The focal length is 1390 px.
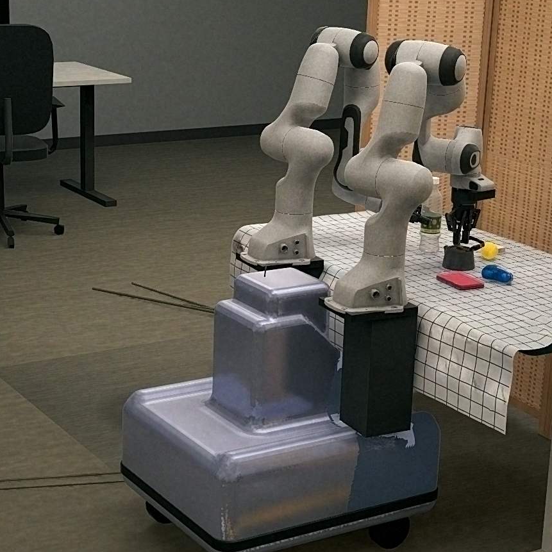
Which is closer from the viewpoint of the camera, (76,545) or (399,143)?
(399,143)

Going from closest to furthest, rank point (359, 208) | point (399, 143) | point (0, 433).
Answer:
point (399, 143), point (0, 433), point (359, 208)

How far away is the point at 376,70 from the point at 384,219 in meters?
0.727

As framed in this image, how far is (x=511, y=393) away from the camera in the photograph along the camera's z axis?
4976mm

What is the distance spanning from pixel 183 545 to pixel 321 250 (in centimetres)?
97.6

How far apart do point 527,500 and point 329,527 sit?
866 millimetres

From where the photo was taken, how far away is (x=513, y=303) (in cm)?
376.7

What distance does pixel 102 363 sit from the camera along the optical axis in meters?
5.410

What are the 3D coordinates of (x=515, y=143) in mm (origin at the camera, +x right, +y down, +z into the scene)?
(832, -458, 4833)

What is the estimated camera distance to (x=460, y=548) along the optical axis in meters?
3.988

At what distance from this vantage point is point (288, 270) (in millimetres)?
3905

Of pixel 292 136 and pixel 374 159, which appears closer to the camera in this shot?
pixel 374 159

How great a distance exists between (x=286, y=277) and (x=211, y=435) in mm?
477

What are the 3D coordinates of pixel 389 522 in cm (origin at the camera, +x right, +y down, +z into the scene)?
(32.0, 69.5, 393.5)

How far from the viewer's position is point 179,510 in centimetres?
374.0

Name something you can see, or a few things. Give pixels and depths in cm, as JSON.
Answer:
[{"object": "black kettle", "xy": [452, 258], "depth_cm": 406.8}, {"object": "red flat case", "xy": [452, 279], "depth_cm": 391.9}, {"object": "clear plastic bottle", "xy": [432, 245], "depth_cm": 422.7}]

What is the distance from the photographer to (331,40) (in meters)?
4.035

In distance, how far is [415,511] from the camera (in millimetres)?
3897
